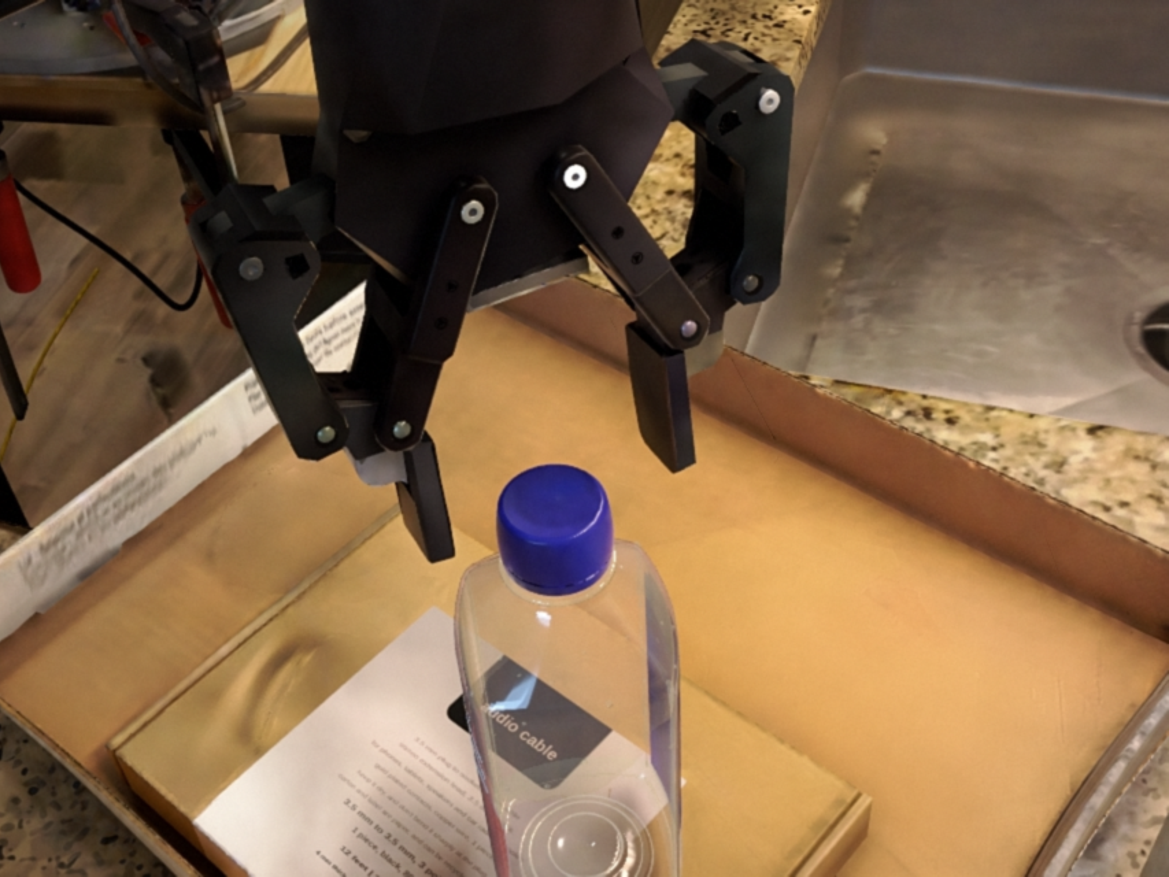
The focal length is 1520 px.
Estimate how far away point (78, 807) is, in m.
0.589
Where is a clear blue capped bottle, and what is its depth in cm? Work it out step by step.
Location: (562, 785)
Edges: (466, 711), (679, 707)
Size in pixels = sqrt((679 - 466)^2 + (711 - 707)^2) = 213 px
Physical size: about 5.9 cm
Distance from the camera = focal length * physical size / size in pixels = 1520 * 5.9 / 213 = 42.1 cm
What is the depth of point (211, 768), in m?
0.559
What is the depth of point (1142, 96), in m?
1.102
